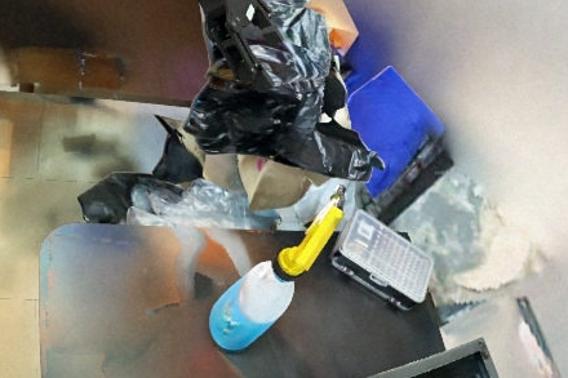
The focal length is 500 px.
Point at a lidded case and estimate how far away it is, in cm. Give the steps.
Pixel: (362, 245)
Edges: (339, 232), (427, 290)
Apparent size = sqrt((427 - 339)**2 + (290 - 232)**2) = 105 px
Actual size ~ 16.3 cm
Depth = focal length * actual size / apparent size = 500 * 16.3 / 105 = 77.6 cm
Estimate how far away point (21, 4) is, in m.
1.160
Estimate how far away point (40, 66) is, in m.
1.070
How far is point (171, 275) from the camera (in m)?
0.627
